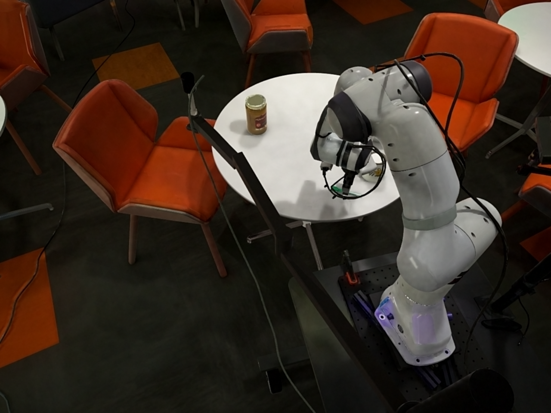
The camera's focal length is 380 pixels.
How far off is the orange chair at column 168, row 185 from whoever took this picture? Report lengths in m.
Answer:
1.87 meters
Please give distance of the orange chair at column 168, row 185 from the peanut butter jar at column 254, row 127. Report lengths in m.
Answer:
0.55 meters
Say the depth of the peanut butter jar at column 254, row 127. Report lengths in m.
Answer:
1.63 meters
Find the distance between the point at column 193, row 282 and the camera. Report lengths in m.
Answer:
2.07 meters
For this image, determine the depth of the point at column 71, row 291. Report lengths in m.
Answer:
2.05 meters
